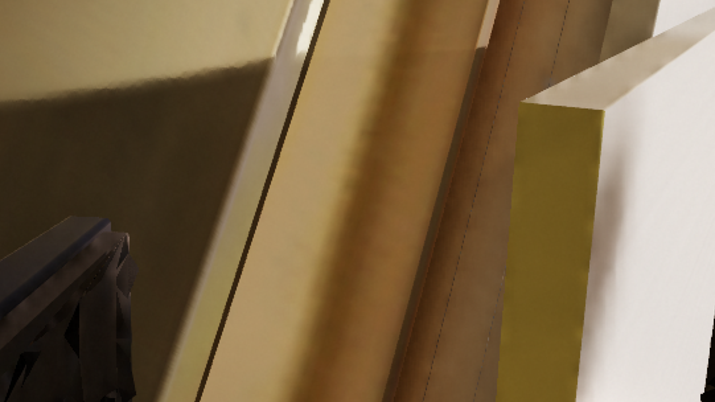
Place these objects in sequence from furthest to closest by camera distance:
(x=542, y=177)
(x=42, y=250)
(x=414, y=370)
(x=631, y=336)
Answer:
1. (x=414, y=370)
2. (x=631, y=336)
3. (x=542, y=177)
4. (x=42, y=250)

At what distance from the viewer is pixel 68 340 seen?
70 millimetres

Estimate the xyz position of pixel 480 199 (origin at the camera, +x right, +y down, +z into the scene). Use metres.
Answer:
(0.024, 0.000, 0.196)

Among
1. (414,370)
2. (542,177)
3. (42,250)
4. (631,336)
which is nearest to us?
(42,250)

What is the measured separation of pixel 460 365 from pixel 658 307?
1.49 inches

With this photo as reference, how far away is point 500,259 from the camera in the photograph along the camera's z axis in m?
0.190

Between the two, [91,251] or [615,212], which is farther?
[615,212]

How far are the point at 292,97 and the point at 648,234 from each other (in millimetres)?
94

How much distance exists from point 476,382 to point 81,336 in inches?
4.74

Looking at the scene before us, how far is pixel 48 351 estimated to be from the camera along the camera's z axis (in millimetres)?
66

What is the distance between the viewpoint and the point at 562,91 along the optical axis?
0.116 meters

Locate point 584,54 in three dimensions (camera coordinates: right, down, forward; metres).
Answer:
(0.046, -0.029, 0.201)

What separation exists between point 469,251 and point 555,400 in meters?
0.080

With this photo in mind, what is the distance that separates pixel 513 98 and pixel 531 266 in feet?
0.316

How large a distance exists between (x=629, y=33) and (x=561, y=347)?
0.102m

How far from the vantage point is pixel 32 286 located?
0.069 metres

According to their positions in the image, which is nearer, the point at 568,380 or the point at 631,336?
the point at 568,380

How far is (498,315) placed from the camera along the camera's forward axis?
0.608ft

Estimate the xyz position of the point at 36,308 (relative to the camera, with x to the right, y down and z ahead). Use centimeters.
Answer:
(-2.1, 0.7, 6.6)

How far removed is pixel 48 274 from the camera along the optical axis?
2.83 inches

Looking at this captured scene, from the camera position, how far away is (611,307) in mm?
127

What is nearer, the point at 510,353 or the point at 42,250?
the point at 42,250

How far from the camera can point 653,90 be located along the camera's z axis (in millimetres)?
136
